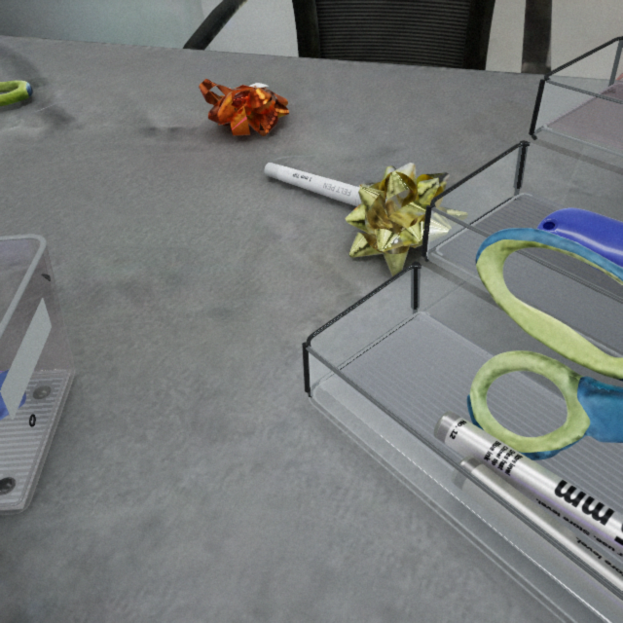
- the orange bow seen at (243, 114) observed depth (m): 0.47
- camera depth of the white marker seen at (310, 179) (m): 0.41
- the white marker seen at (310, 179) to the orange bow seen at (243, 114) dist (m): 0.10
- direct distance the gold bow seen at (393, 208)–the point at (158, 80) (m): 0.35
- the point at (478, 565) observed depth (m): 0.22
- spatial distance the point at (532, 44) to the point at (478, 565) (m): 0.89
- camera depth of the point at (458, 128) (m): 0.47
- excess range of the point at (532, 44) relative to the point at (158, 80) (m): 0.32
